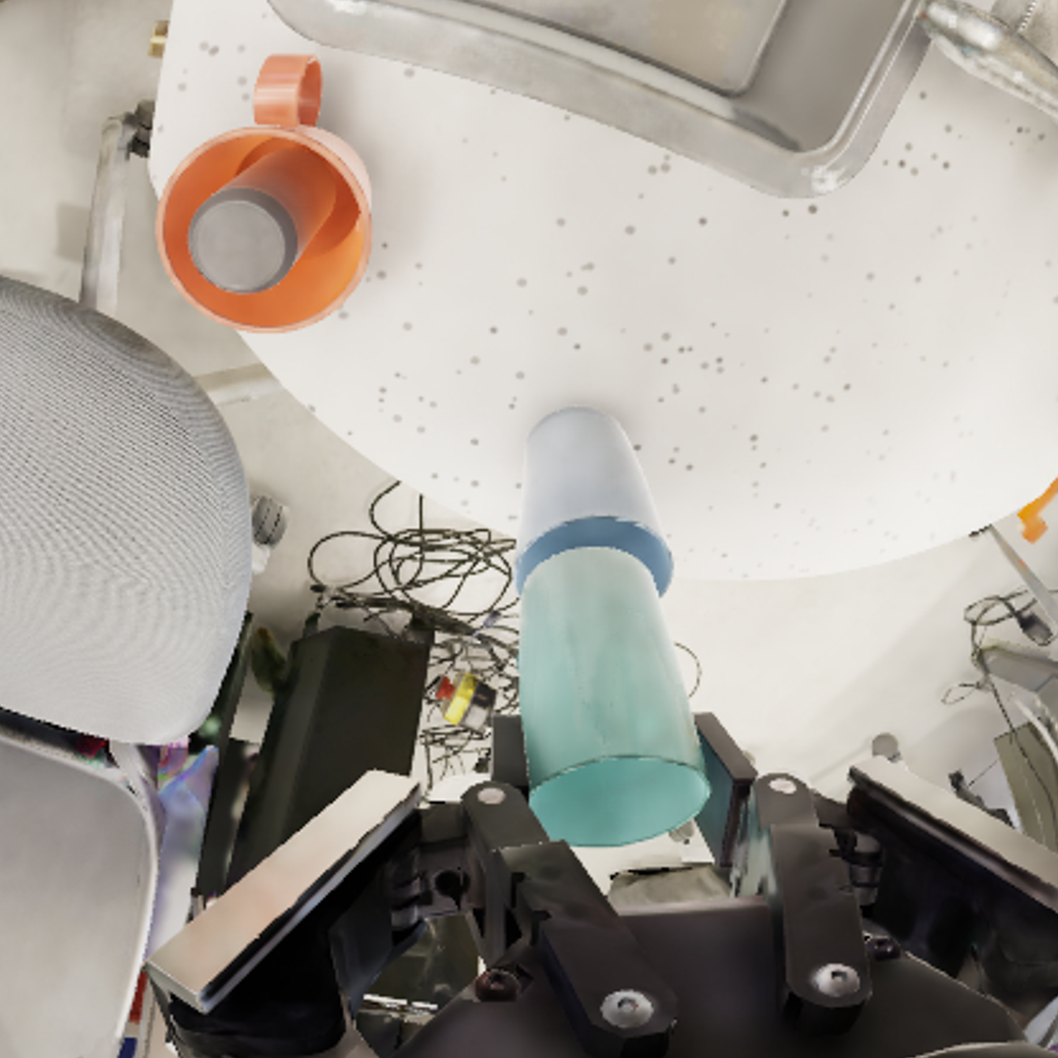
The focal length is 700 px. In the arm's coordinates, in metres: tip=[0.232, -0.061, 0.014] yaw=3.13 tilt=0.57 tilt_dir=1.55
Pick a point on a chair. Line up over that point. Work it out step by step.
Chair: at (97, 489)
Where the gripper would land: (588, 612)
Error right in the image ≈ -0.269 m
Error up in the image ≈ -0.087 m (measured parallel to the ground, though from here the point appears above the landing spot)
Image right, in the arm's axes = (cos(yaw), sin(yaw)) = (cos(3.13), sin(3.13)) = (-1.000, 0.012)
Image up, in the arm's axes = (-sin(yaw), cos(yaw)) = (-0.012, -1.000)
Move = error right × image right + error up × image up = -0.269 × (-1.000, 0.012) + (-0.087) × (-0.012, -1.000) = (0.270, 0.084) m
Target = tip + move = (0.232, -0.061) + (0.270, 0.084) = (0.502, 0.023) m
Length of the move = √(0.270² + 0.084²) = 0.283 m
Lined up before moving (within 0.02 m)? 0.283 ≥ 0.02, so no
